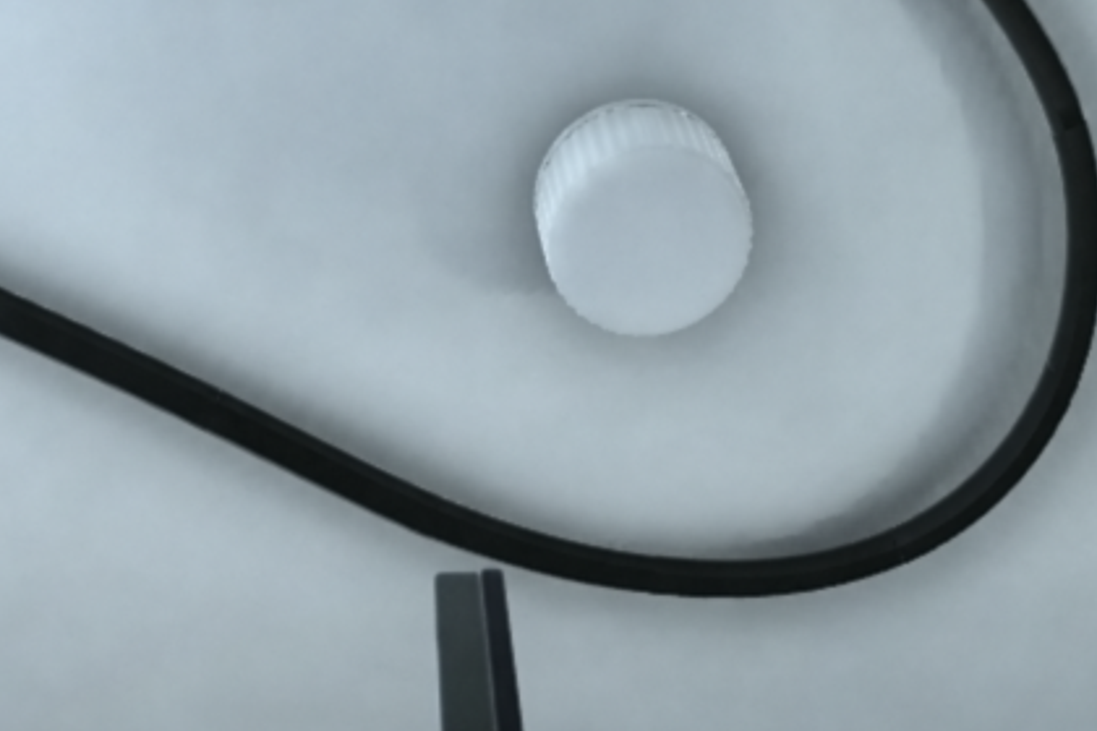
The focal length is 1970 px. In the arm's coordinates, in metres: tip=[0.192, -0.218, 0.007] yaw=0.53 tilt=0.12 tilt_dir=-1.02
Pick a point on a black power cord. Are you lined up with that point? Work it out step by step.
Black power cord: at (1080, 306)
Going straight down, the gripper lands at: (658, 235)
Gap right in the picture ≈ 0.058 m
Gap up in the picture ≈ -0.016 m
Picture right, in the arm's axes = (cos(yaw), sin(yaw)) = (cos(0.53), sin(0.53)) = (0.863, 0.506)
Picture up, in the arm's axes = (-sin(yaw), cos(yaw)) = (-0.506, 0.863)
Move = gap right · picture right + gap up · picture up = 0.058 · (0.863, 0.506) + (-0.016) · (-0.506, 0.863) = (0.058, 0.016) m
New position = tip + move = (0.192, -0.218) + (0.058, 0.016) = (0.250, -0.202) m
Distance to move = √(0.058² + 0.016²) = 0.060 m
Lined up (within 0.02 m)? 0.060 ≥ 0.02, so no
